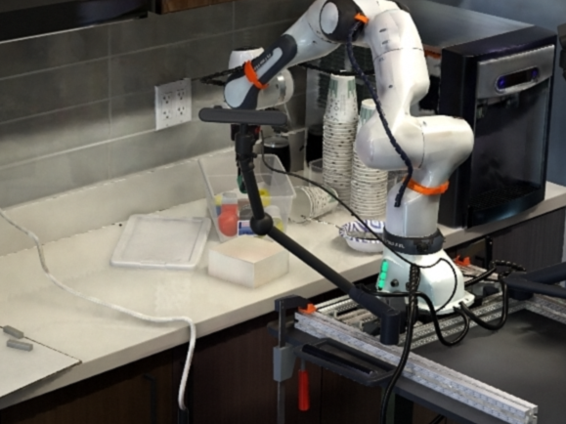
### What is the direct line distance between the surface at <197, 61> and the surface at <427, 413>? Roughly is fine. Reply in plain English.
Approximately 3 ft.

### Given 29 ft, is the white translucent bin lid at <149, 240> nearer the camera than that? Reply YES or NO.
YES

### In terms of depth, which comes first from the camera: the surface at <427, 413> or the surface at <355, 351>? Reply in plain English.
The closer one is the surface at <355, 351>.

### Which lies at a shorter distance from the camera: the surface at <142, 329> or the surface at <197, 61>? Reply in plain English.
the surface at <142, 329>

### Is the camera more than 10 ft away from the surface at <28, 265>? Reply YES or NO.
YES

